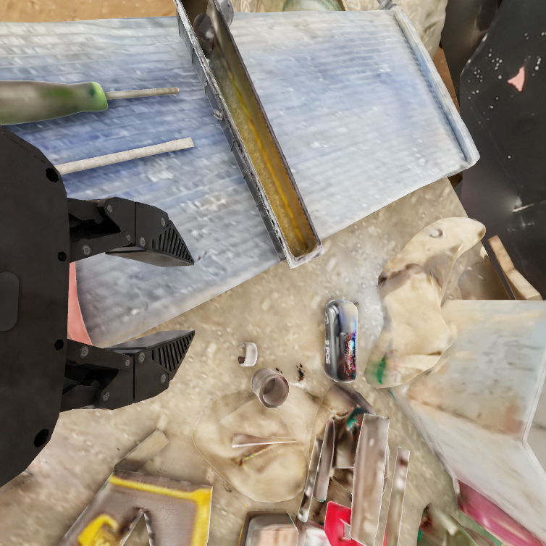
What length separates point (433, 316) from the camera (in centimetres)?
38.2

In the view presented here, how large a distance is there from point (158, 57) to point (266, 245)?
230 mm

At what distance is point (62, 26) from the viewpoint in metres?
0.234

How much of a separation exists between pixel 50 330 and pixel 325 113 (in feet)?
1.232

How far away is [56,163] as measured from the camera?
0.216 metres

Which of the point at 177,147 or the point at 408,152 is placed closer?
the point at 177,147

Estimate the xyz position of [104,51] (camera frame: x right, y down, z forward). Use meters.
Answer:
(-0.164, -0.217, 0.245)

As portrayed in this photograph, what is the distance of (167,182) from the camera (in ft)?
0.818

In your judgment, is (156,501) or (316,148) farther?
(316,148)

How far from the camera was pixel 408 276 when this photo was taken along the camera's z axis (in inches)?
15.50

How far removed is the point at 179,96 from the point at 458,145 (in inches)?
17.38

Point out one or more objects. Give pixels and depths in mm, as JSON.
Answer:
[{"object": "socket", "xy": [271, 393], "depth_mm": 298}, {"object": "long narrow channel", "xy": [239, 124], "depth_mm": 271}]

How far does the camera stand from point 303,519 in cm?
29.6

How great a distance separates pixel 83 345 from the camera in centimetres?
9.4

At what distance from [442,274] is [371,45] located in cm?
38.2

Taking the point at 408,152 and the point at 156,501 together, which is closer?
the point at 156,501

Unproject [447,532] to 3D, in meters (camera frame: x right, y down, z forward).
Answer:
(0.258, 0.383, 0.375)

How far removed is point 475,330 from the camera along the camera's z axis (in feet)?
1.221
